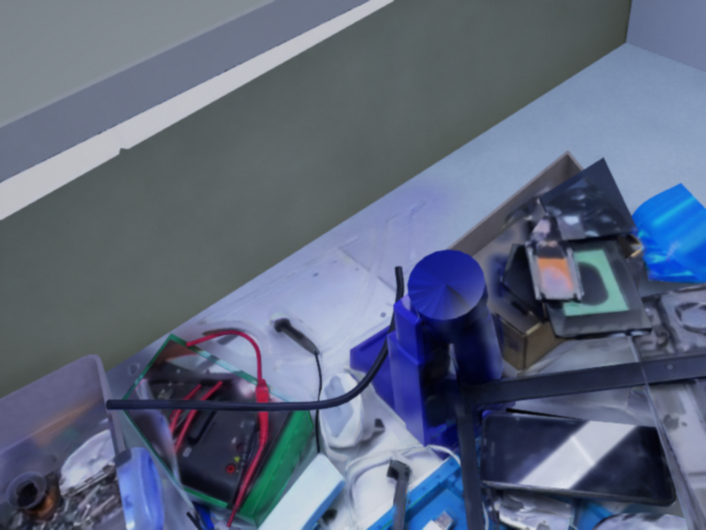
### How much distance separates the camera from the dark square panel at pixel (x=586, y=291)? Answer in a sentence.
From the viewpoint of this photo, the dark square panel at pixel (x=586, y=291) is 63.7cm away.

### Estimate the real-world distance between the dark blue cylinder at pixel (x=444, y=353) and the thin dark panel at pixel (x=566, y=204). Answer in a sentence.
The vector from the dark blue cylinder at pixel (x=444, y=353) to the thin dark panel at pixel (x=566, y=204) has a length of 21.6cm.

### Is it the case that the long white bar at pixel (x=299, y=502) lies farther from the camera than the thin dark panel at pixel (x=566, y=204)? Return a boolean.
False

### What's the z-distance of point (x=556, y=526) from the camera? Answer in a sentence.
The distance from the camera to point (x=556, y=526) is 56.8cm.

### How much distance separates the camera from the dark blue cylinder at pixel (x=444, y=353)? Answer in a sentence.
The dark blue cylinder at pixel (x=444, y=353) appears at a camera distance of 58.4cm.

